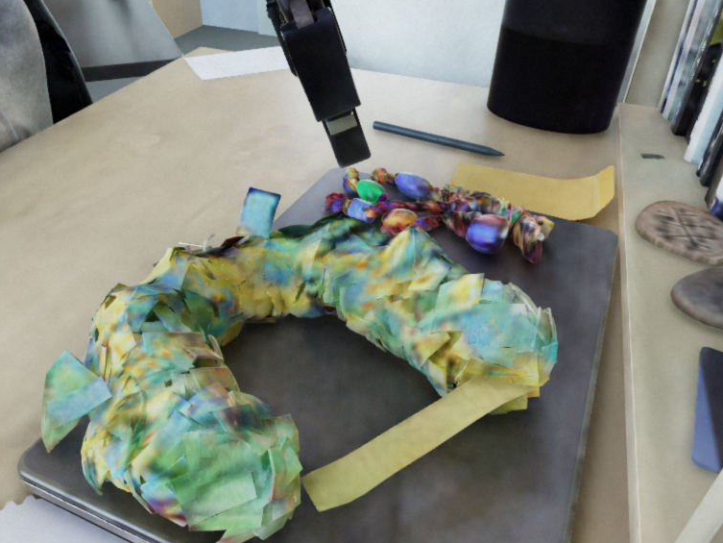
the pen at (391,130) distance from viewpoint: 0.64 m
the brown oval slab at (678,236) distance to camera: 0.46 m
est. distance the spot at pixel (673,351) to the pen at (391,130): 0.37 m
the spot at pixel (428,45) observed depth: 0.86 m
distance camera to the spot at pixel (673,351): 0.37 m
more distant of the spot at pixel (66,404) / the spot at pixel (299,194): The spot at pixel (299,194)
